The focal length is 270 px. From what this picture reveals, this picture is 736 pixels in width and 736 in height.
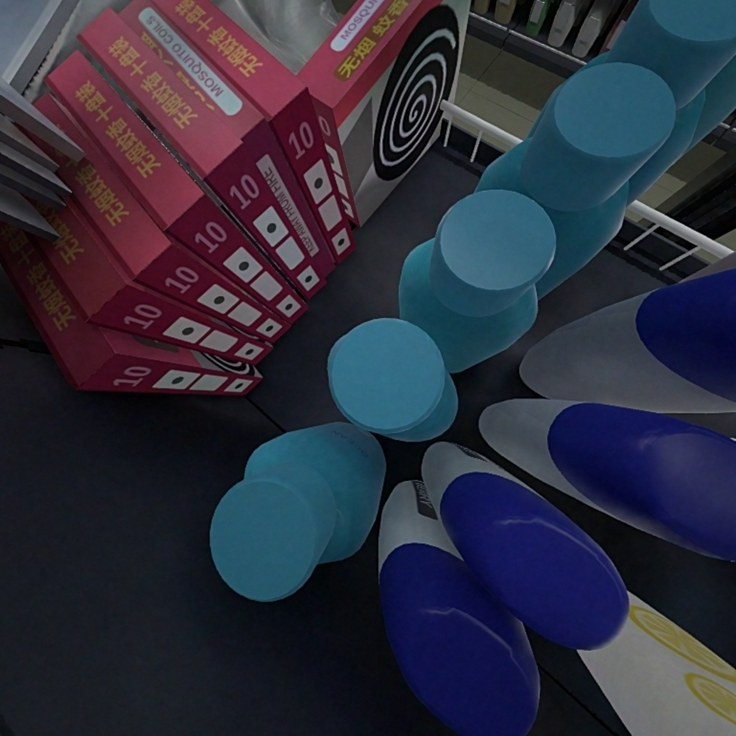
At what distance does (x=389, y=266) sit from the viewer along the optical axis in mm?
257

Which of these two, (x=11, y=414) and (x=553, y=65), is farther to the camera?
(x=553, y=65)

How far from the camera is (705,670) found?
0.118 metres

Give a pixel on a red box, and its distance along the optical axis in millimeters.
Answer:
(134, 302), 130 millimeters

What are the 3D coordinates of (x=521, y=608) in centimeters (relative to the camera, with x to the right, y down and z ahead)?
(4.6, 7.1, 7.9)

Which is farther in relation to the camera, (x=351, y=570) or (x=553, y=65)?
(x=553, y=65)

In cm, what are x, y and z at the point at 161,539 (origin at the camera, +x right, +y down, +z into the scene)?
(-7.2, 6.0, 9.3)

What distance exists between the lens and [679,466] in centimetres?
7.4

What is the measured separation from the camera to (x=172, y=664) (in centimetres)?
6.8

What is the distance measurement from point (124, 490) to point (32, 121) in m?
0.163

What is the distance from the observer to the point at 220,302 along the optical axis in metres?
0.175

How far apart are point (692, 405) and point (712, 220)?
27.89 inches

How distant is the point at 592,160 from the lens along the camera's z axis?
0.257 feet

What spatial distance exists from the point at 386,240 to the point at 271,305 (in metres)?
0.129

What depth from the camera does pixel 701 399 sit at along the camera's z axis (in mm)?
105

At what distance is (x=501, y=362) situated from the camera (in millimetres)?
232

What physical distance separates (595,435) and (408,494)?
111 mm

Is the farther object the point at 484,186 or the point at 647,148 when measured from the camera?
the point at 484,186
